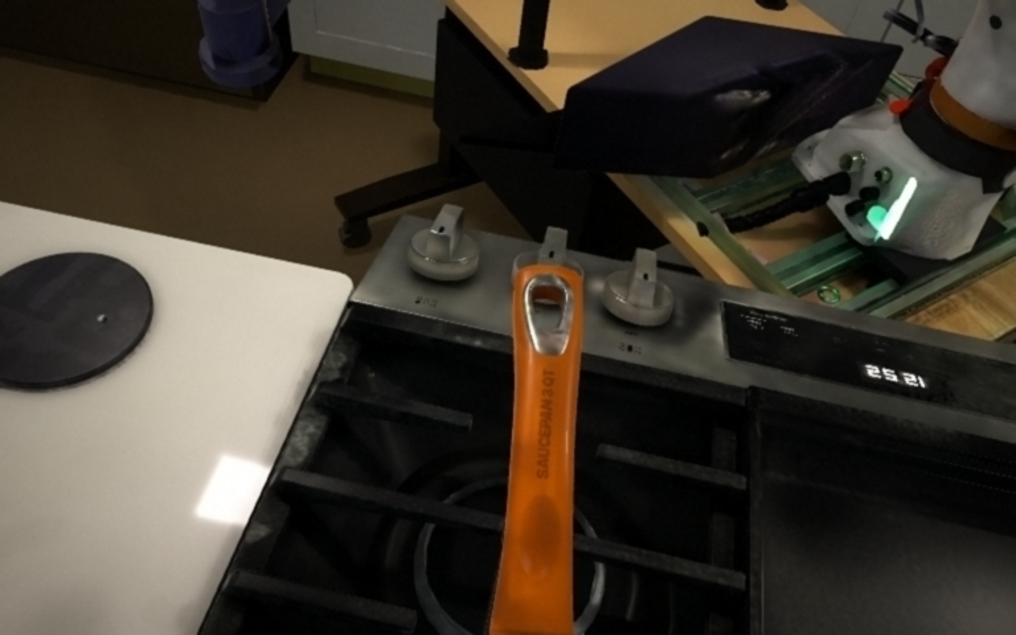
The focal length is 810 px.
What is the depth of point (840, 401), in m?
0.531
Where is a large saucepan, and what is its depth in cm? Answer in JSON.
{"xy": [556, 367], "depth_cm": 28.9}
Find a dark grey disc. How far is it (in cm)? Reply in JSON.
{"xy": [87, 320], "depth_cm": 51.3}
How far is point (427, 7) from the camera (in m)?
1.938
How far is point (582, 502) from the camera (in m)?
0.498
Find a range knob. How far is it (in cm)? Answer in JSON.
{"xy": [447, 242], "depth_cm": 55.6}
